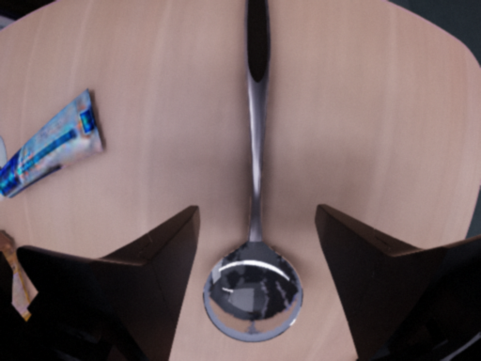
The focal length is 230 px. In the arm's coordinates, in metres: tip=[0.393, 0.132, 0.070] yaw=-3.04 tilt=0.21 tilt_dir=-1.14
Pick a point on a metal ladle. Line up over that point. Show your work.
Metal ladle: pixel (261, 298)
Where the gripper would land: (258, 192)
Offset right in the picture ≈ 0.004 m
Offset up in the picture ≈ -0.081 m
Picture right, in the arm's axes = (cos(yaw), sin(yaw)) = (cos(-3.04), sin(-3.04)) = (-0.995, -0.101)
Picture up, in the arm's axes = (-sin(yaw), cos(yaw)) = (0.101, -0.995)
Move = offset right × picture right + offset up × picture up = 0.004 × (-0.995, -0.101) + (-0.081) × (0.101, -0.995) = (-0.012, 0.080) m
New position = tip + move = (0.393, 0.132) + (-0.012, 0.080) = (0.381, 0.212) m
Length of the move = √((-0.012)² + 0.080²) = 0.081 m
Lined up to begin with (within 0.02 m)? 0.081 ≥ 0.02, so no
